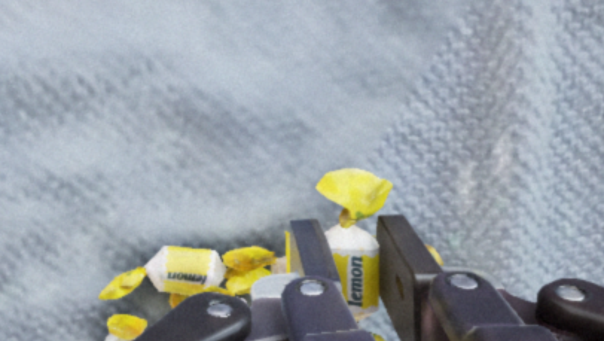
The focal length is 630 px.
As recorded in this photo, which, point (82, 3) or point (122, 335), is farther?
point (122, 335)

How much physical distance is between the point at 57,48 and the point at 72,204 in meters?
0.05

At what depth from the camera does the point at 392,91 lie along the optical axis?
0.21 meters

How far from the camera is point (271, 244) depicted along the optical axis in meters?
0.22

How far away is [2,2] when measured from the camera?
18.5 centimetres

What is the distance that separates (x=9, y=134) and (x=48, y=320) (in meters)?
0.07

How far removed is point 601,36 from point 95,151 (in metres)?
0.17

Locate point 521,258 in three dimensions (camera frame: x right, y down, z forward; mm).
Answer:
(76, 31, 227)

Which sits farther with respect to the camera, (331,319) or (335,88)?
(335,88)

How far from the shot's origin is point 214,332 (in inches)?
4.22

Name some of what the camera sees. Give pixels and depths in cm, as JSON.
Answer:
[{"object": "sweet", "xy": [256, 255], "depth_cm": 20.6}]

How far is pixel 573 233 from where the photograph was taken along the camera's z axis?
0.23m

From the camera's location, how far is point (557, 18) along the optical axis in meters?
0.20

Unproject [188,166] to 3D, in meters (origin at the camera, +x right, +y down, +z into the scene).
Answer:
(-0.038, -0.001, 0.208)

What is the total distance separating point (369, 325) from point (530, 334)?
131mm

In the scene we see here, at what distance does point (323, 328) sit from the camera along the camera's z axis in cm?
10.8

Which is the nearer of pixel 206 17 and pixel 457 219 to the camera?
pixel 206 17

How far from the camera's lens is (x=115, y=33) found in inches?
7.52
